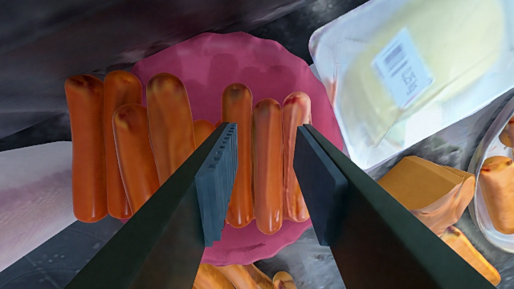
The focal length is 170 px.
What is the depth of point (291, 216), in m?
0.15
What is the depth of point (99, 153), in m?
0.12
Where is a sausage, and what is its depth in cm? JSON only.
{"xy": [267, 182], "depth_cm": 13.5}
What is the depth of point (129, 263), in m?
0.02
